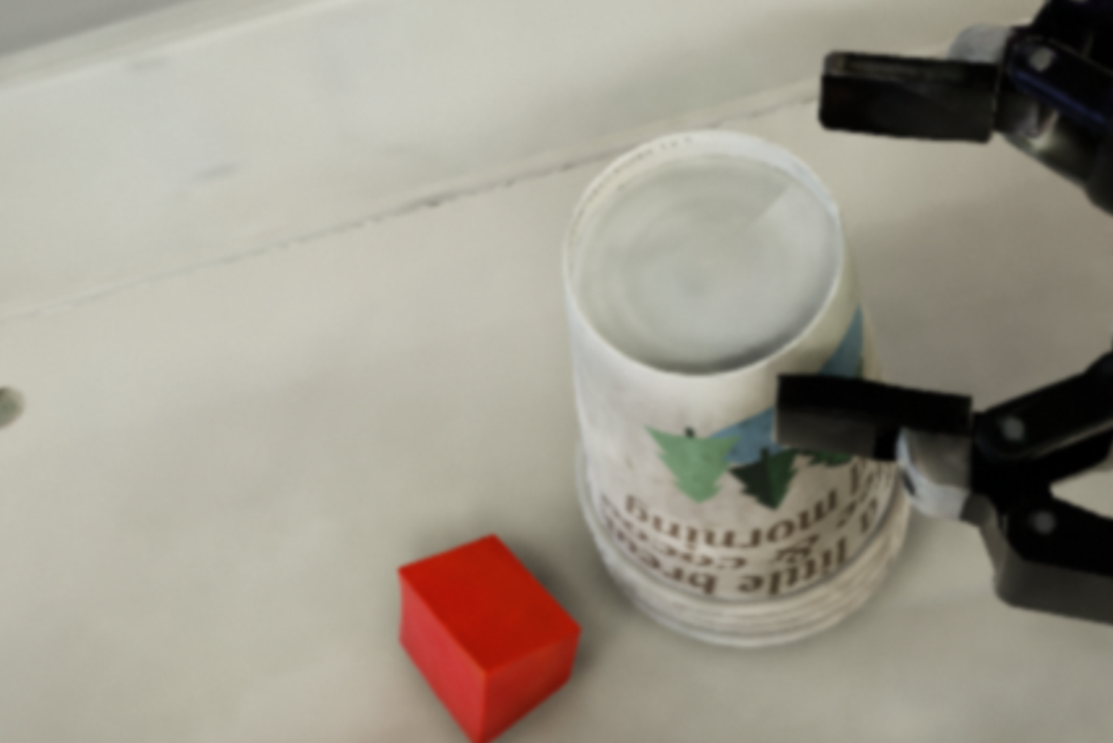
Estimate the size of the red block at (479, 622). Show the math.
Physical size ≈ 5.1 cm
Endpoints: (430, 555), (539, 703)
Size in the image = sqrt((539 - 430)^2 + (703 - 555)^2) = 184 px
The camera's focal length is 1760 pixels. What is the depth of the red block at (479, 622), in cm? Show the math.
Depth = focal length * physical size / size in the image = 1760 * 5.1 / 184 = 48.8 cm
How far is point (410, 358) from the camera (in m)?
0.54
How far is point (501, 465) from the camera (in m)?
0.52
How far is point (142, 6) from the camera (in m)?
0.48
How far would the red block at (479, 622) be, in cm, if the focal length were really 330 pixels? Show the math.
Depth = focal length * physical size / size in the image = 330 * 5.1 / 184 = 9.1 cm
